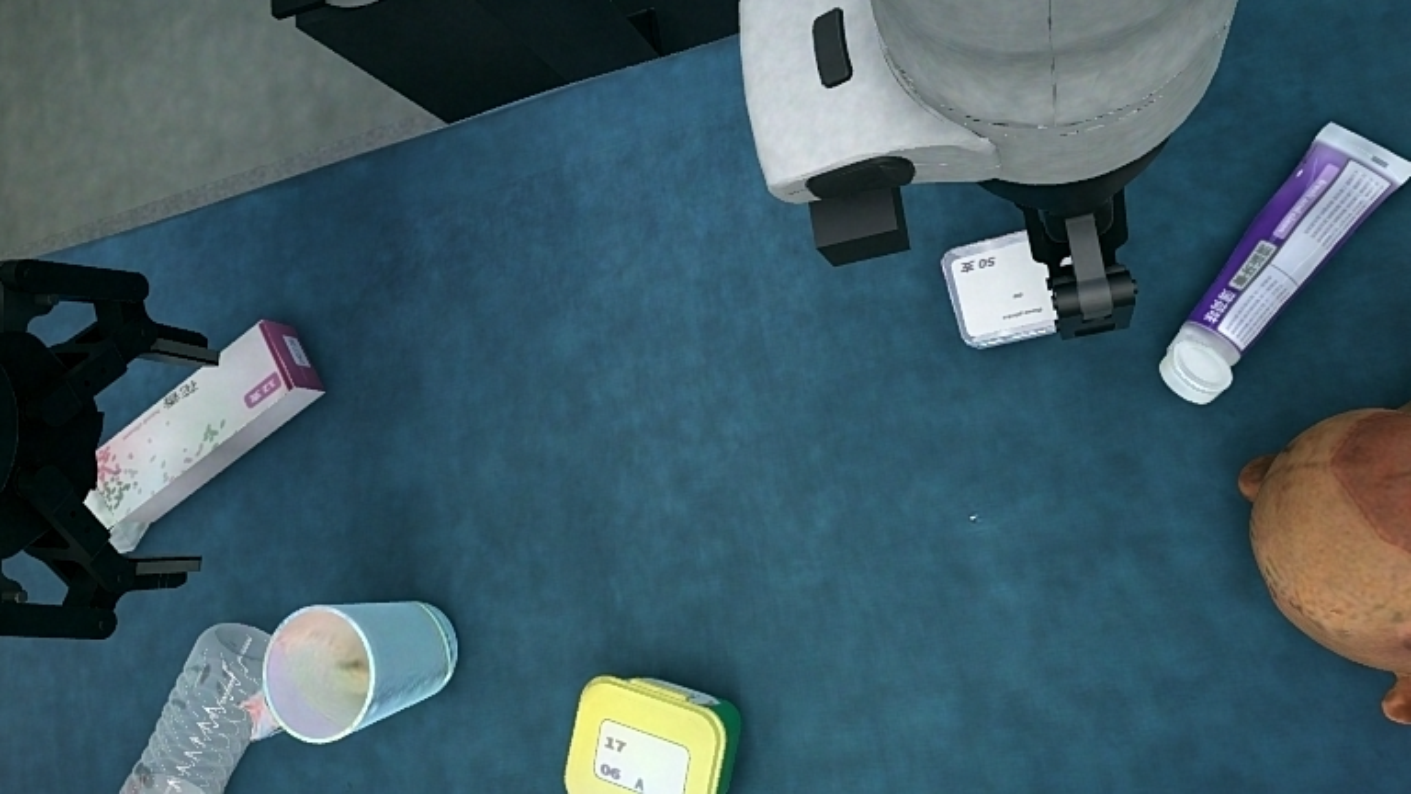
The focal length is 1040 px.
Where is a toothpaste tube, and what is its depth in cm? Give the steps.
Position in the image: (1252, 276)
Edge pixels: (1204, 327), (1375, 143)
Size in pixels = √((1375 − 1204)² + (327 − 143)²) = 251 px
True size ≈ 13.2 cm
Distance from the camera = focal length × true size / size in pixels = 1040 × 13.2 / 251 = 54.7 cm
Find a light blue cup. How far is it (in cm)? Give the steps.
Position in the image: (329, 693)
Edge pixels: (262, 675), (453, 668)
Size in pixels = √((453 − 262)² + (675 − 668)²) = 191 px
True size ≈ 11.6 cm
Distance from the camera = focal length × true size / size in pixels = 1040 × 11.6 / 191 = 63.2 cm
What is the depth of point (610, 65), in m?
1.044
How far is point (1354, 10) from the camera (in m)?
0.562
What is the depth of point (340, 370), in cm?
75.0
